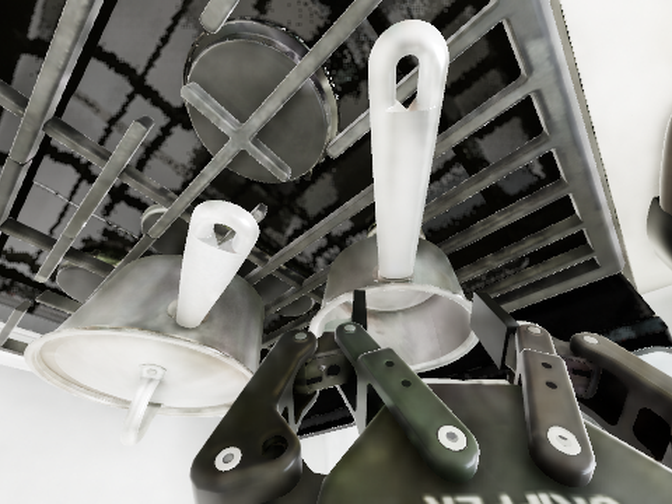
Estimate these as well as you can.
### Tell me the distance between the camera and the silver pot at (130, 298).
a) 12.5 cm
b) 2.9 cm
c) 6.0 cm
d) 25.9 cm
d

### Tell me by how much point (44, 252) is farther from the camera than point (581, 441).
a) 36.7 cm
b) 72.1 cm
a

### In this photo, does point (660, 367) lie less than 60 cm from the point the shot was taken from?
a) Yes
b) No
a

### I want to know how far the silver pot at (130, 298) is from point (44, 252).
a) 8.7 cm
b) 27.4 cm
c) 4.9 cm
d) 15.5 cm
b

### Figure out whether the steel lid at (132, 360) or point (191, 179) is nearer the camera.
a) point (191, 179)
b) the steel lid at (132, 360)
b

### Pick the nearer of the saucepan without lid at (422, 280) and point (23, 447).
a) point (23, 447)
b) the saucepan without lid at (422, 280)
b

### From the camera, how far is point (625, 83)?
a) 20.0 cm
b) 32.2 cm
a

